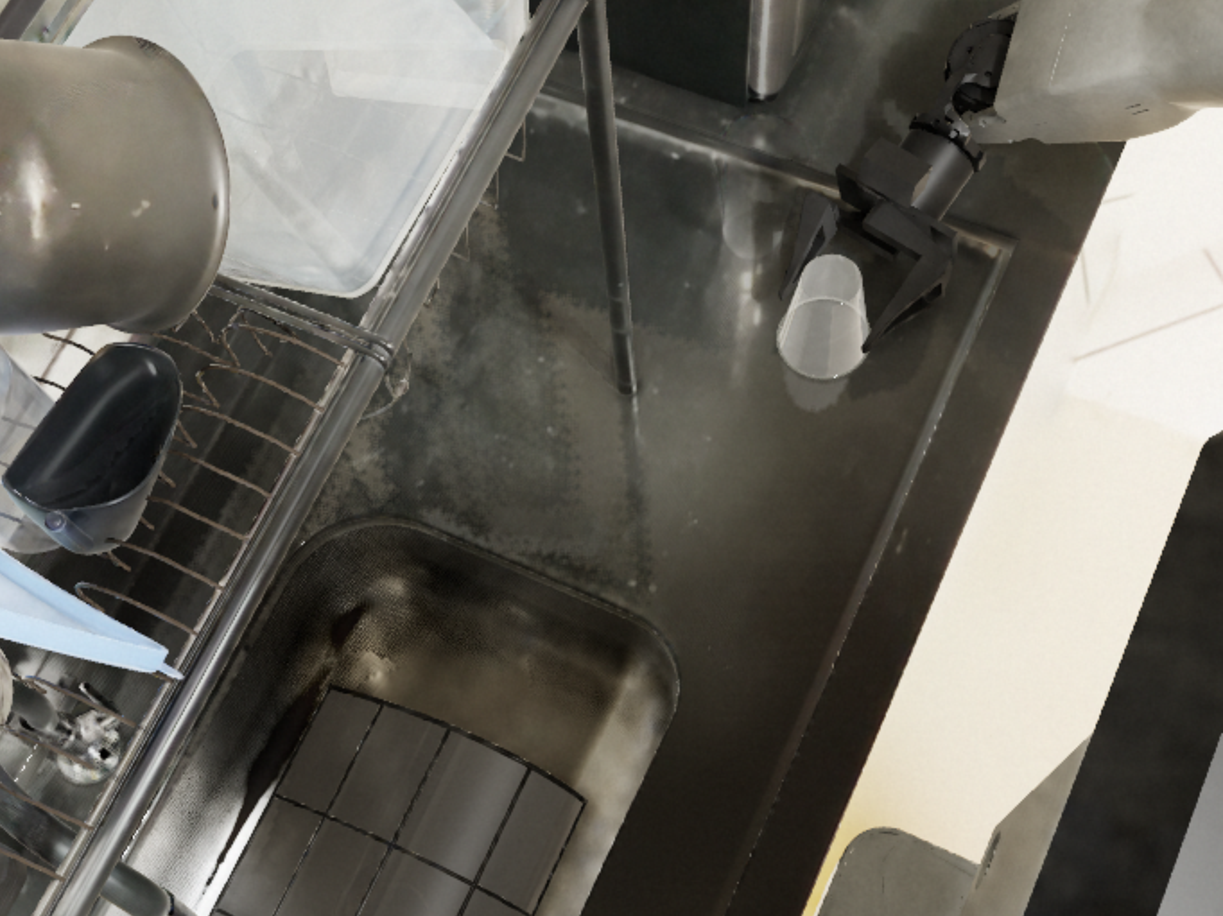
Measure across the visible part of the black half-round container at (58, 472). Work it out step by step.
Real span ~ 5.8 cm
Edges: (52, 406), (155, 478)
Span in the image = sqrt((155 - 52)**2 + (478 - 406)**2) = 126 px
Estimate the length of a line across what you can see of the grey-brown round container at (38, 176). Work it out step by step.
Real span ~ 11.7 cm
Edges: (38, 43), (38, 332)
Span in the image = 332 - 43 = 289 px
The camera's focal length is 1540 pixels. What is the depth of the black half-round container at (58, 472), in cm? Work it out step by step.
Distance from the camera = focal length * real span / span in the image = 1540 * 5.8 / 126 = 70.9 cm
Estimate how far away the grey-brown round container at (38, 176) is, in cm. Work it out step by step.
Distance from the camera = focal length * real span / span in the image = 1540 * 11.7 / 289 = 62.3 cm
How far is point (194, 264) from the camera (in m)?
0.682
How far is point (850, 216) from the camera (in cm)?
118.5
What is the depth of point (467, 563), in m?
1.227
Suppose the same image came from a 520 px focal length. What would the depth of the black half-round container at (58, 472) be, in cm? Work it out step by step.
Distance from the camera = focal length * real span / span in the image = 520 * 5.8 / 126 = 23.9 cm
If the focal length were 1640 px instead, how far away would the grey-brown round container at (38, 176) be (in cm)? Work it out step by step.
Distance from the camera = focal length * real span / span in the image = 1640 * 11.7 / 289 = 66.4 cm
